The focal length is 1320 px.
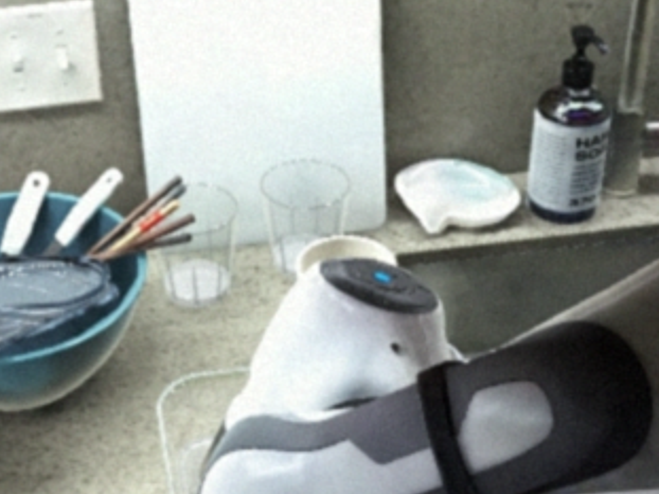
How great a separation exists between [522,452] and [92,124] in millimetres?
892

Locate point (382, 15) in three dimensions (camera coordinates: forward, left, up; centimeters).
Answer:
(136.5, -5.4, 23.8)

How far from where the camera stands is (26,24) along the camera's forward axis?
4.179 feet

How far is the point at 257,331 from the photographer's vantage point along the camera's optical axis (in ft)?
4.224

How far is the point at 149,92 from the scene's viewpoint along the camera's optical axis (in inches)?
51.42

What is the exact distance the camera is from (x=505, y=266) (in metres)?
1.431

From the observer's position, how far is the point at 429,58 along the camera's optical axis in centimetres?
140.7

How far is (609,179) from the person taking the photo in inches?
57.87

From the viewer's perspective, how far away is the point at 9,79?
1305mm

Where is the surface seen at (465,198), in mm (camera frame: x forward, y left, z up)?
(1471, -146, 54)

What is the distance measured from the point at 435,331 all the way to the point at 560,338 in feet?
0.608

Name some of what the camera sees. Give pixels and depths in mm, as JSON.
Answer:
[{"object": "hand soap bottle", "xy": [571, 128], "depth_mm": 1367}]

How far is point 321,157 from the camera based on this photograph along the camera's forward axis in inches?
54.20
